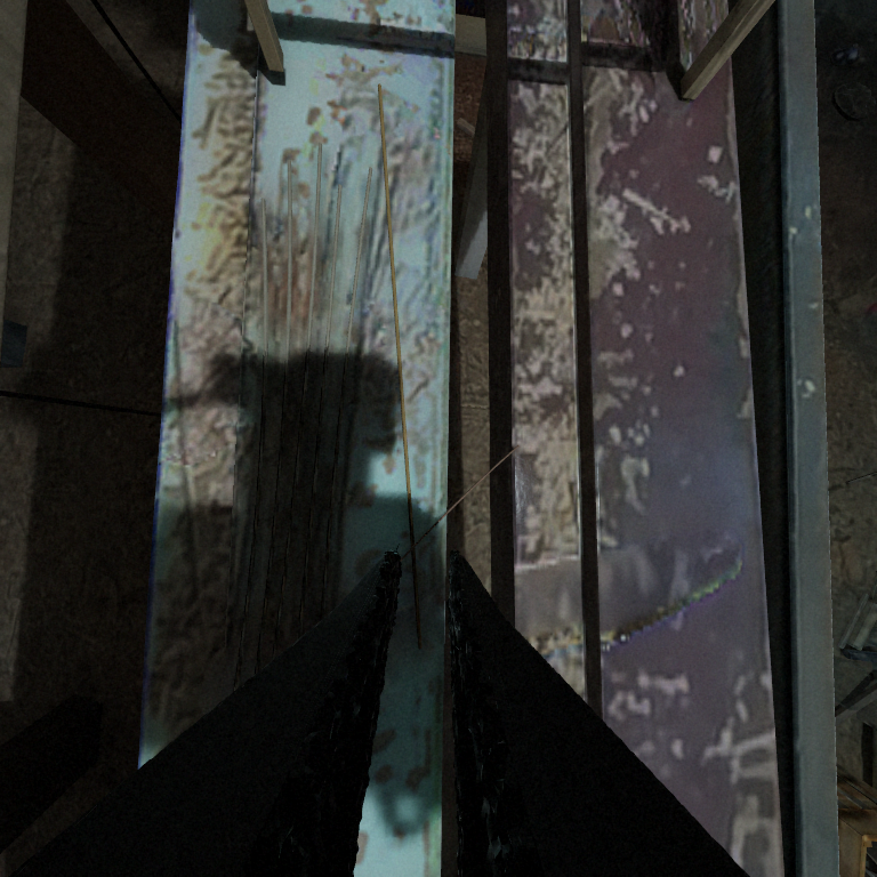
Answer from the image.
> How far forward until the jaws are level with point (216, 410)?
5.0 centimetres
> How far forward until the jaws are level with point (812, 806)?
0.9 centimetres
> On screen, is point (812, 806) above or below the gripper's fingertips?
below
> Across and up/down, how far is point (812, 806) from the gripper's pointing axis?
right: 24.8 centimetres, down: 20.9 centimetres
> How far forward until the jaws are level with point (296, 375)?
5.2 centimetres
